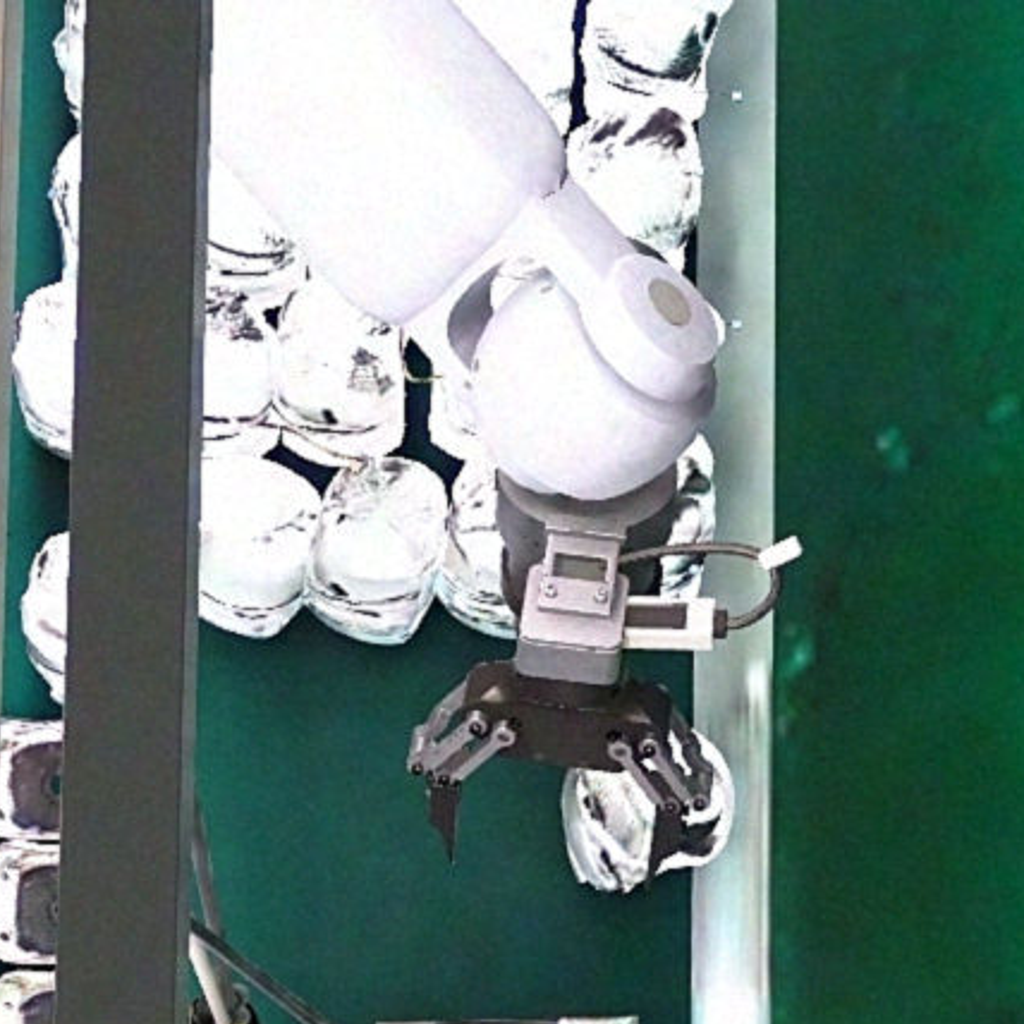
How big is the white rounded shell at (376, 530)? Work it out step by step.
Real size ≈ 7.6 cm
Edge pixels: (376, 457), (376, 600)
Size in the image = 600 − 457 = 143 px
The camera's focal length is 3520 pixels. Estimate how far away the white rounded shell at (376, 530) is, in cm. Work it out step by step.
Distance from the camera = focal length × real size ÷ size in the image = 3520 × 7.6 ÷ 143 = 187.1 cm
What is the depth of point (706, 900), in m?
1.898
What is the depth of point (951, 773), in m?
1.903
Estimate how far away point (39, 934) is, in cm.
192.0
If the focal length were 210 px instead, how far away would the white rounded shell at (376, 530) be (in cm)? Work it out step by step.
Distance from the camera = focal length × real size ÷ size in the image = 210 × 7.6 ÷ 143 = 11.2 cm
